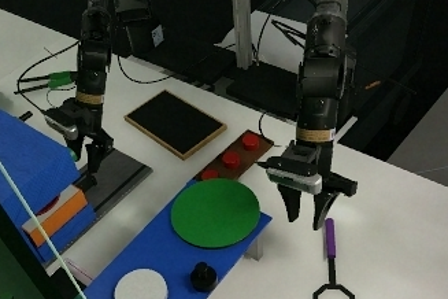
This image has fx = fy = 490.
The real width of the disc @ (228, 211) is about 15.4 centimetres.
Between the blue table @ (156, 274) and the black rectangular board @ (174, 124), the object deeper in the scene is the black rectangular board.
